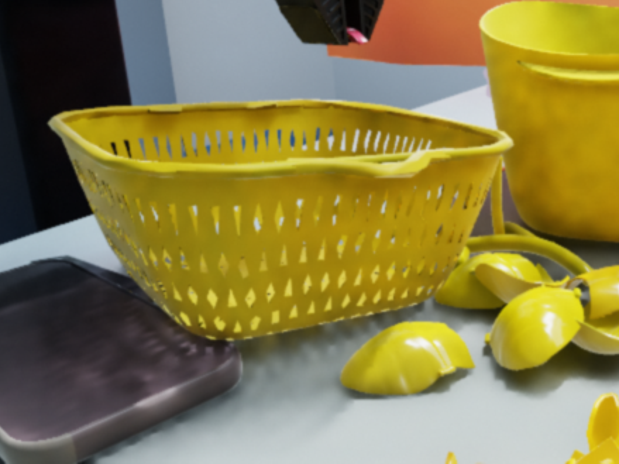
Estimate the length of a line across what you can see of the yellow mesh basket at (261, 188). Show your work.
Actual span ≈ 14.5 cm
Opposite edges: (97, 223), (477, 214)
Span in the image = √((477 − 97)² + (223 − 214)²) = 380 px
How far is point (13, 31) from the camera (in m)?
0.902
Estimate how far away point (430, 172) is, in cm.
29.8
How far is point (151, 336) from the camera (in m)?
0.314
